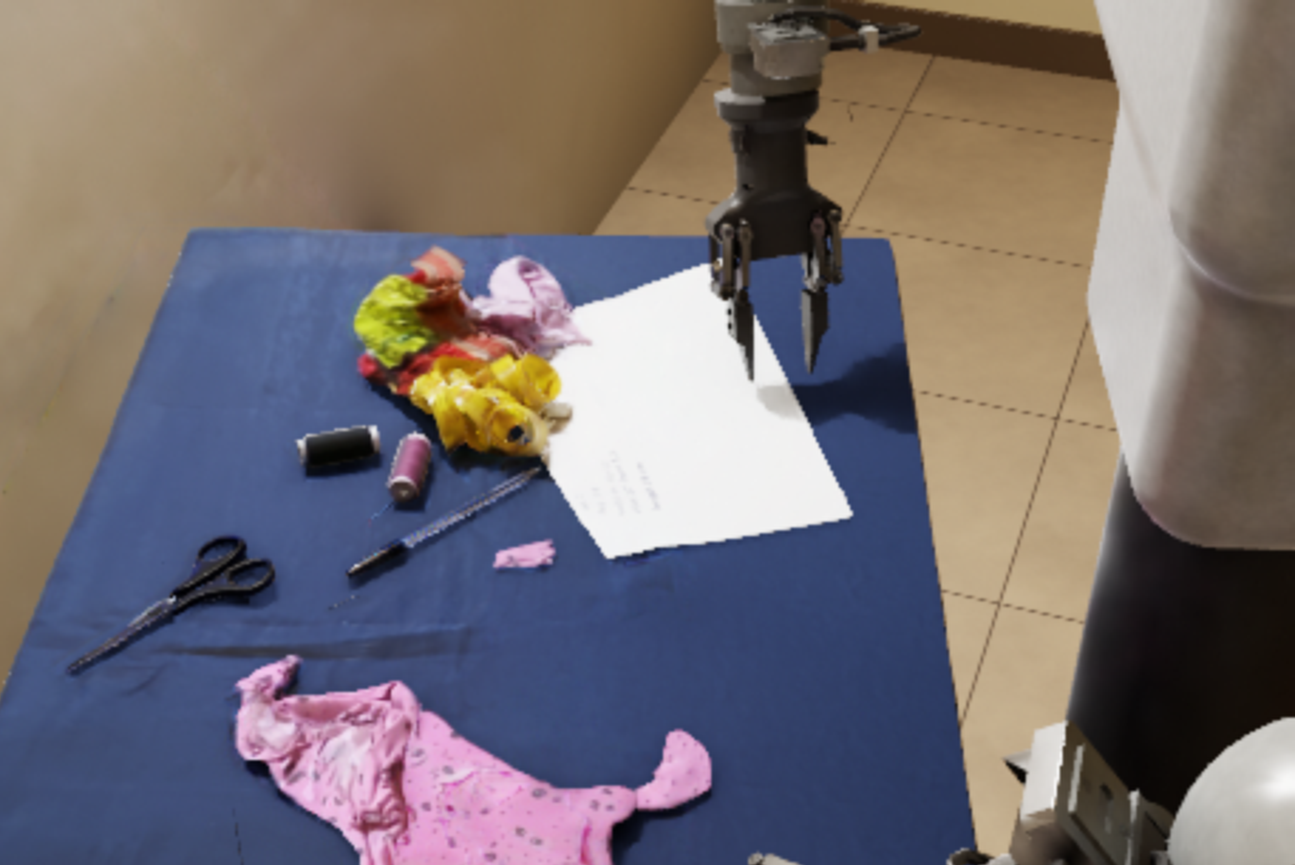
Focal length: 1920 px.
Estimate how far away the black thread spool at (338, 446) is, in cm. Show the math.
Actual size: about 5.6 cm
Opposite edges: (298, 454), (379, 439)
Apparent size = sqrt((379 - 298)^2 + (454 - 439)^2) = 82 px
Depth = focal length * actual size / apparent size = 1920 * 5.6 / 82 = 131.1 cm
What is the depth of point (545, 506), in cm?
128.2
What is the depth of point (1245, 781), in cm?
53.1
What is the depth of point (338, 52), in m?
2.12
